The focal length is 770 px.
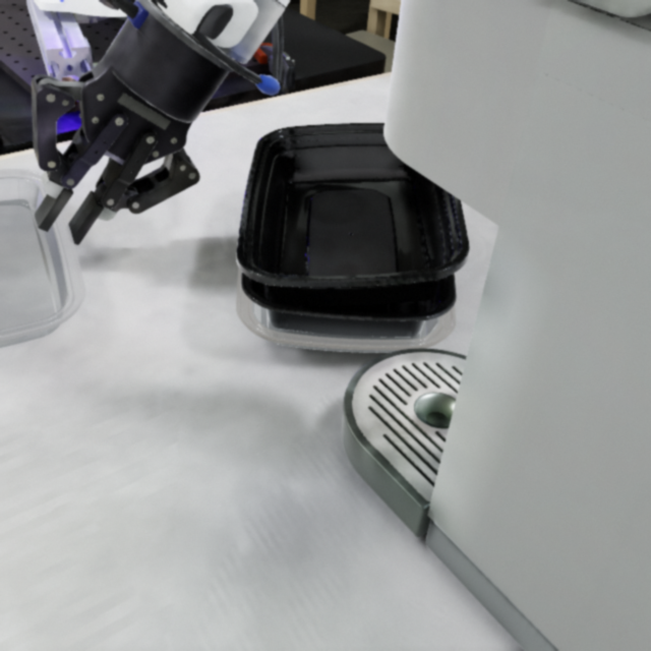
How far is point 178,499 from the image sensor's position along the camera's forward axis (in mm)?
421

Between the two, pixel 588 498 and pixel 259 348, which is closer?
pixel 588 498

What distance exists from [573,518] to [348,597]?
0.129 m

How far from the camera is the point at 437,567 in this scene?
0.400m

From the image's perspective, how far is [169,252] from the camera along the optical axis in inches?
23.82

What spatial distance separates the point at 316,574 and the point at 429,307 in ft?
0.671

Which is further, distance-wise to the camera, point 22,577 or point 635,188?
point 22,577

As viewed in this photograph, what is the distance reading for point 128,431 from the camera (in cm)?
45.7

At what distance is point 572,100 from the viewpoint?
0.795 feet

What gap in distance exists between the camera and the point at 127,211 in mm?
648

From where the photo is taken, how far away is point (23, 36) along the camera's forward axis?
983mm

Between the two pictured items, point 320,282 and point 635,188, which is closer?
point 635,188

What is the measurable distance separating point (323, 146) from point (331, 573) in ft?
1.215

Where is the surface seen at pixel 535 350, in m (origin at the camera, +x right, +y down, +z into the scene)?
(0.079, 0.009, 0.292)

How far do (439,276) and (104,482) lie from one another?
229 millimetres

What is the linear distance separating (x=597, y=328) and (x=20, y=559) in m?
0.297

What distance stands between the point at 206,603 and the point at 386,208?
34.2 cm

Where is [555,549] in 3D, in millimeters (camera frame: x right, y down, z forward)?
(95, 93, 321)

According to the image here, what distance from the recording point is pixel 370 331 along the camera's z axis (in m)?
0.521

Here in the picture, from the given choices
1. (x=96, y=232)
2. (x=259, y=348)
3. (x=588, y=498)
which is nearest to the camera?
(x=588, y=498)

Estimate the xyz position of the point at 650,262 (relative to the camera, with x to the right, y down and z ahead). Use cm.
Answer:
(10.0, -1.9, 23.9)

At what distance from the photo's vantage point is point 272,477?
438 mm

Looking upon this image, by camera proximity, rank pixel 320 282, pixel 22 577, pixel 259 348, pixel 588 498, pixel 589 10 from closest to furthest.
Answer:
1. pixel 589 10
2. pixel 588 498
3. pixel 22 577
4. pixel 320 282
5. pixel 259 348
